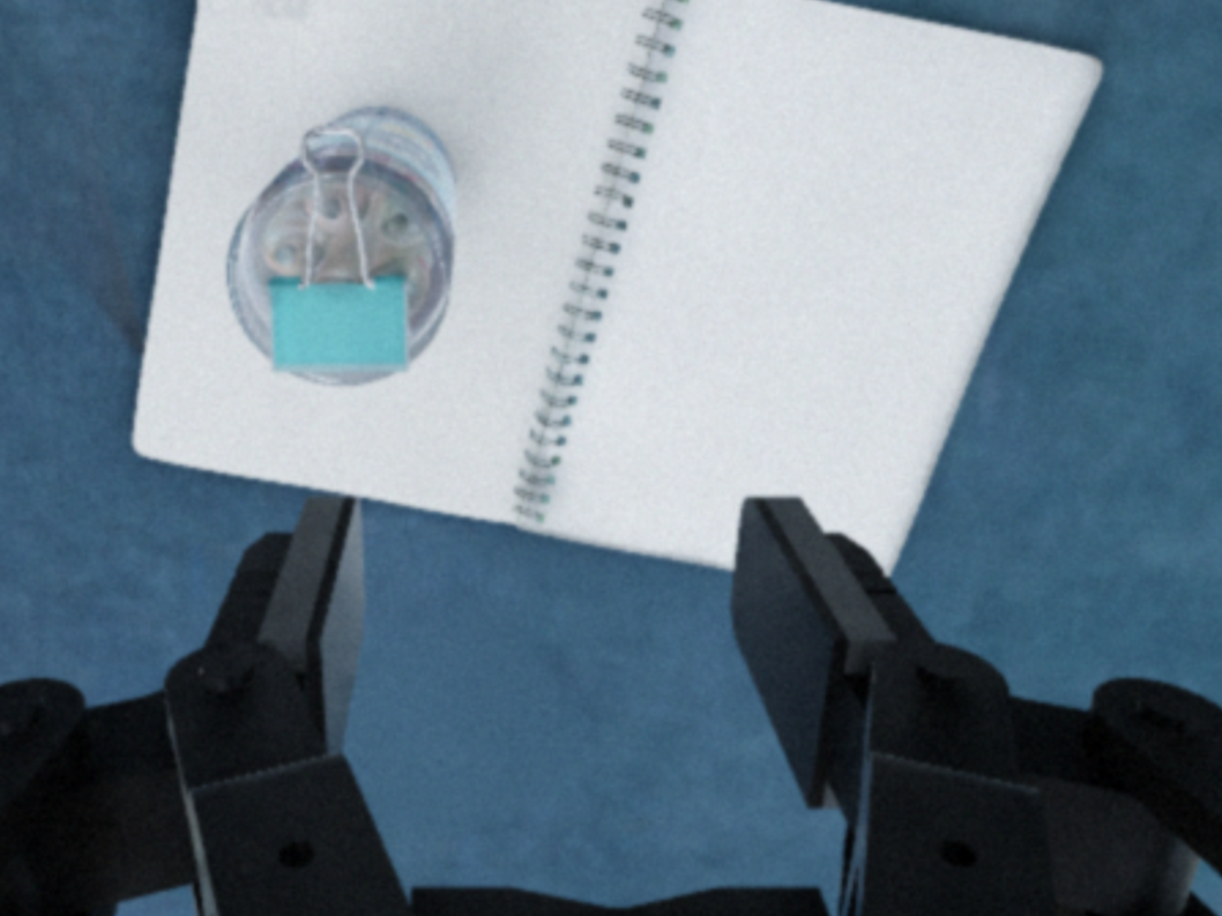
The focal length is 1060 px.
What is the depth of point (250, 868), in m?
0.074
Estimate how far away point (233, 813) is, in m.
0.078
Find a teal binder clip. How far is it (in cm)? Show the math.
Position in the image: (370, 326)
Endpoints: (330, 125), (341, 371)
Span in pixels = √((341 - 330)² + (371 - 125)²) = 246 px
Actual span ≈ 5.4 cm
Depth = focal length · actual span / span in pixels = 1060 · 5.4 / 246 = 23.3 cm
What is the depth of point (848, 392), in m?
0.400
